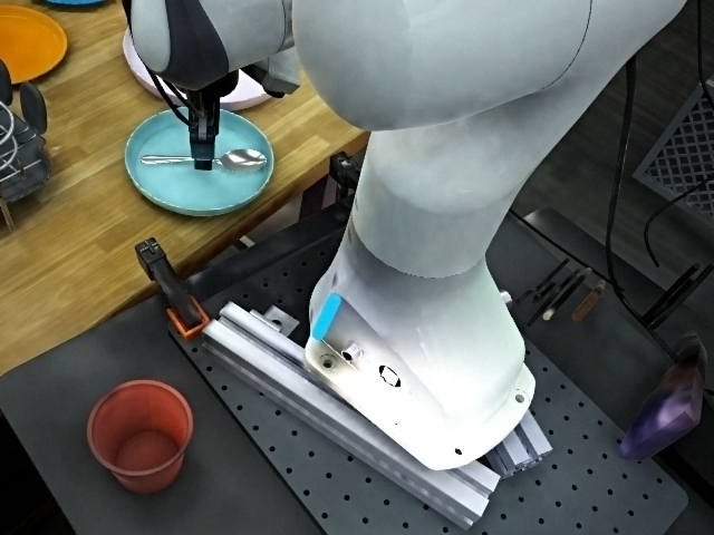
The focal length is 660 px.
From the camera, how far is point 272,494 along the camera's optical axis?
59.0cm

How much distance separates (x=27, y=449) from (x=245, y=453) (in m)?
0.187

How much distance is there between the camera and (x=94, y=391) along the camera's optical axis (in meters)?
0.616

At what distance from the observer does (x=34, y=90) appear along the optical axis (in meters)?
0.697

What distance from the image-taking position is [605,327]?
0.771 metres

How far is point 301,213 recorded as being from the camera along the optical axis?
1286mm

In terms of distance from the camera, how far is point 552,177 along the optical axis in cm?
206.8

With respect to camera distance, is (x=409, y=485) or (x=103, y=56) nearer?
(x=409, y=485)

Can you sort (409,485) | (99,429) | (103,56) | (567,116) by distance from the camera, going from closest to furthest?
(567,116) → (99,429) → (409,485) → (103,56)

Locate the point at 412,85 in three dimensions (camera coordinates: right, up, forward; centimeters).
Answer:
(2.5, 8.1, 29.5)

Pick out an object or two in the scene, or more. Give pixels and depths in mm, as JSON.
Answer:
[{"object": "red cup", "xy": [158, 437], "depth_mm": 597}, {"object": "silver spoon", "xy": [233, 163], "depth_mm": 874}, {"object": "turquoise plate", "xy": [179, 194], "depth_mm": 827}]

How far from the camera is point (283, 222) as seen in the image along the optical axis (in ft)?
5.798

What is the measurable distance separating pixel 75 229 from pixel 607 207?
1.675 meters

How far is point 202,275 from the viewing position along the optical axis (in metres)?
0.712

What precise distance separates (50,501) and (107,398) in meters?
0.750

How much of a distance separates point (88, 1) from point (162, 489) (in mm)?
784

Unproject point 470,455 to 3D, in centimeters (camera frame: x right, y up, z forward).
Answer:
(9.4, -15.6, 55.0)

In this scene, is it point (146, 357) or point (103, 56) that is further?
point (103, 56)
